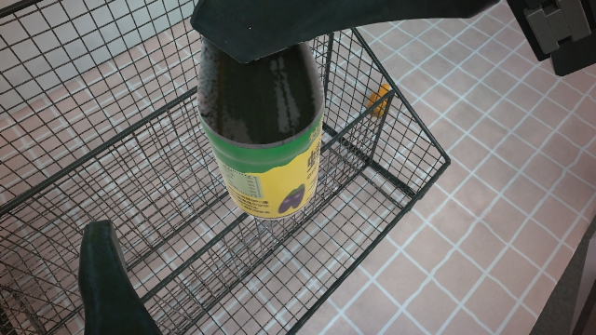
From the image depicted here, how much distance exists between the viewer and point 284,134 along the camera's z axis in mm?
143

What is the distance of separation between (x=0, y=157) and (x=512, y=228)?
602mm

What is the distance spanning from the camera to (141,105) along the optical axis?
47.9cm

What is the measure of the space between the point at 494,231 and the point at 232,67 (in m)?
0.393

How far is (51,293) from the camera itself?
0.356 m

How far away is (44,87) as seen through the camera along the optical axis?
0.472 m

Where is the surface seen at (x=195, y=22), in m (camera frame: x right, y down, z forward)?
(-0.029, -0.041, 0.103)

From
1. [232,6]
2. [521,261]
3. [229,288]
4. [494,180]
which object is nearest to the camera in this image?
[232,6]

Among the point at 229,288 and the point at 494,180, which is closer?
the point at 229,288

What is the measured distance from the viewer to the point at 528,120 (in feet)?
1.625

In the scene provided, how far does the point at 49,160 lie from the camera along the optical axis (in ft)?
1.415

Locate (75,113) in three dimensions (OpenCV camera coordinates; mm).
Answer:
(-285, -69, 467)

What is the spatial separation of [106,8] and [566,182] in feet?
2.029

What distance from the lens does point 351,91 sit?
0.506m

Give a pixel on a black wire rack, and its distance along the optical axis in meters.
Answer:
[424,190], 0.294 meters

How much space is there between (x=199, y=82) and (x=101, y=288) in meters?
0.087

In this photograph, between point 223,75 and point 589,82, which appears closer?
point 223,75

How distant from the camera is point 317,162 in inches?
7.46
